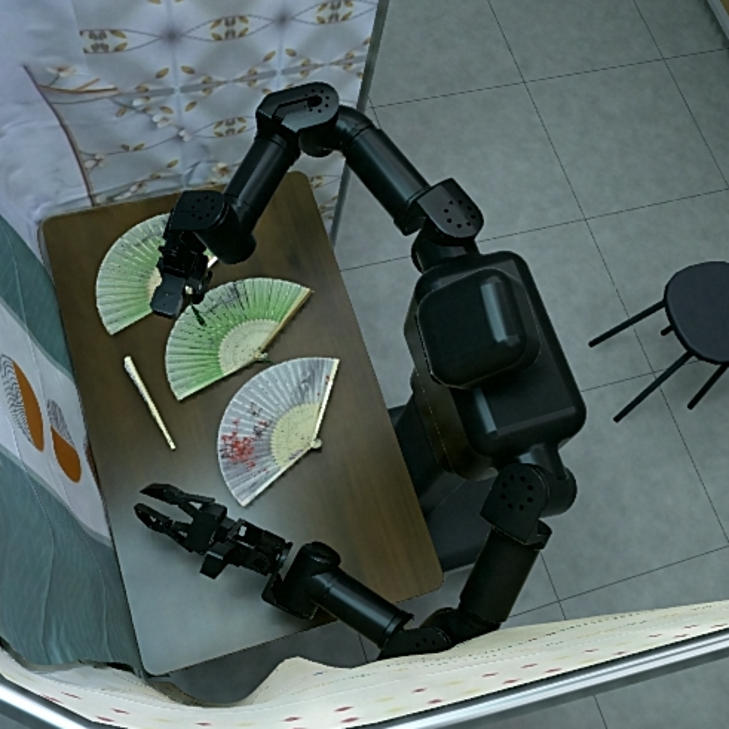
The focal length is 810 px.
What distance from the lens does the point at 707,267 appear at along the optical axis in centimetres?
231.1

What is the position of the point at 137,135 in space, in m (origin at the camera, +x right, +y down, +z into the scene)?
(-0.456, -0.454, 1.653)

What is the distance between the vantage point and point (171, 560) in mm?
1517

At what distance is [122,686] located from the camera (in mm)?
1063

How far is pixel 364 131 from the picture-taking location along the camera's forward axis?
1.41 meters

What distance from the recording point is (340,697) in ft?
2.31

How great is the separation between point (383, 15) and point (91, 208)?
73.6cm

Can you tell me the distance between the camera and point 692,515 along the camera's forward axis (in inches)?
99.38

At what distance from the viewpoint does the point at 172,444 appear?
1.59 meters

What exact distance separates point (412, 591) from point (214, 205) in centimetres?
81.4

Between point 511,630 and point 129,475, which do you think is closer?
point 511,630

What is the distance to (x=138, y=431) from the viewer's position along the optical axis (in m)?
1.61

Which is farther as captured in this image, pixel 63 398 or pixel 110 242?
pixel 110 242

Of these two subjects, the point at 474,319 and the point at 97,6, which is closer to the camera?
the point at 474,319

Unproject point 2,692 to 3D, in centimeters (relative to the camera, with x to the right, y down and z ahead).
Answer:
(-25.2, 22.9, 54.2)

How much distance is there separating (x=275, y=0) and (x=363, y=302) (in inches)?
49.77

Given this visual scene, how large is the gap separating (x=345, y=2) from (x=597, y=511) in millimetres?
1648
